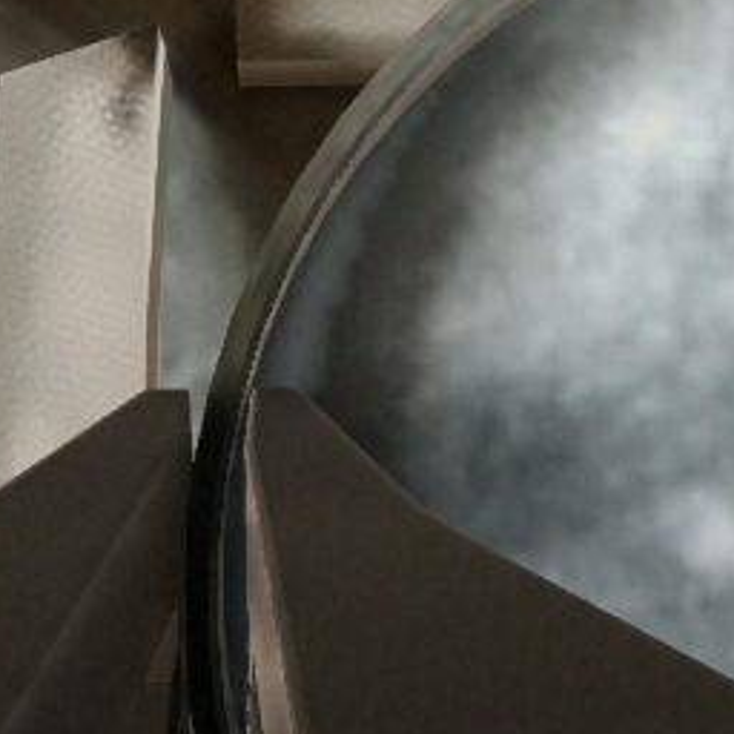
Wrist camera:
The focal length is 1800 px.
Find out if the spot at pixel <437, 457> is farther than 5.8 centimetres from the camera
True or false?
True
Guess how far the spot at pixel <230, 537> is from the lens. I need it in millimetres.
115 millimetres
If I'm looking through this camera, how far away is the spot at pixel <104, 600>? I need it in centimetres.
6.9 centimetres
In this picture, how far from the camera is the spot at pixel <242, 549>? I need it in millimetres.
115 millimetres
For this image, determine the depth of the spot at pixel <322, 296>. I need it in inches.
4.5 inches
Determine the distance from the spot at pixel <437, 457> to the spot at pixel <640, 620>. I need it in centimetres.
1.6 centimetres
